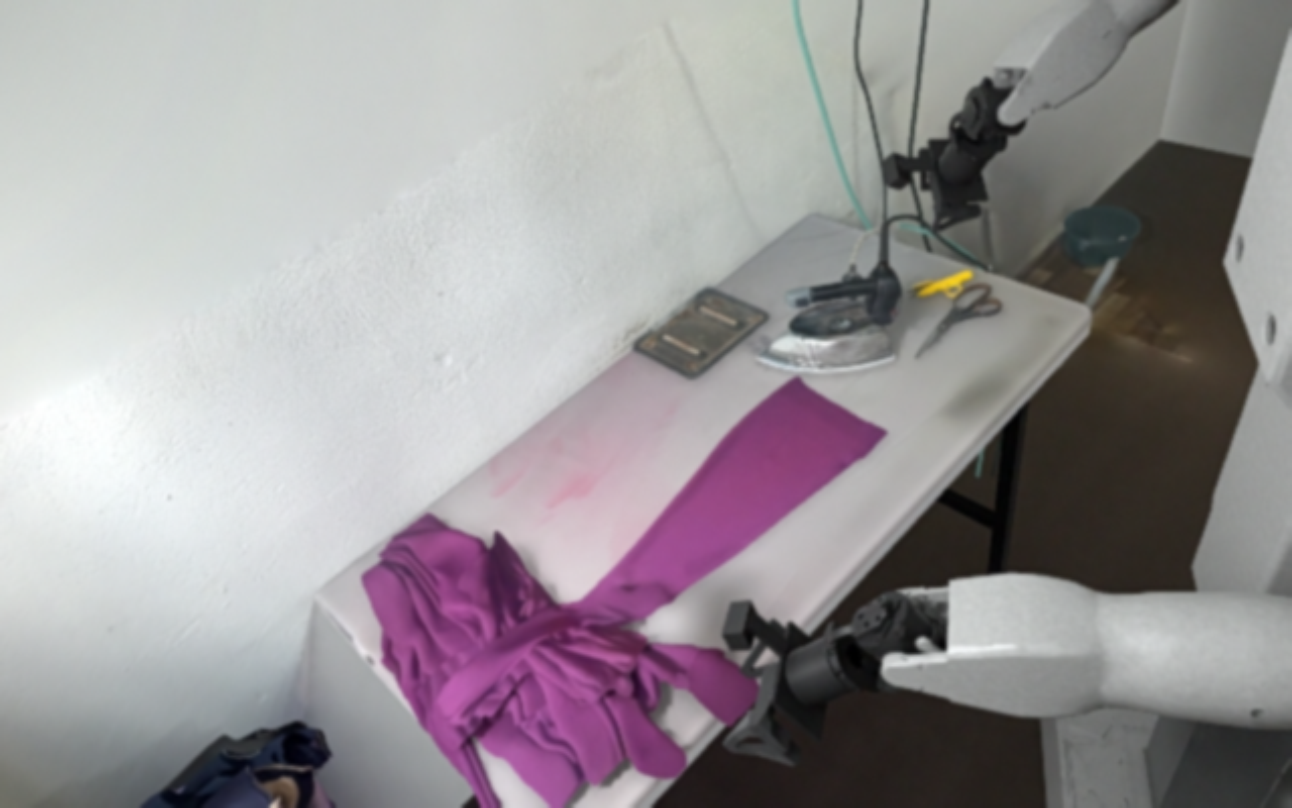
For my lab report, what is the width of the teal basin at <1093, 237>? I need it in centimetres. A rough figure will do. roughly 21 centimetres
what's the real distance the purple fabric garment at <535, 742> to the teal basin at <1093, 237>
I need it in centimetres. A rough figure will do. roughly 247 centimetres
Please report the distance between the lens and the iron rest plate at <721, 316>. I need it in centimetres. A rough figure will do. roughly 166 centimetres
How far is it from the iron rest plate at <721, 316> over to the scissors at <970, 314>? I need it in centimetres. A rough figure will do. roughly 43 centimetres
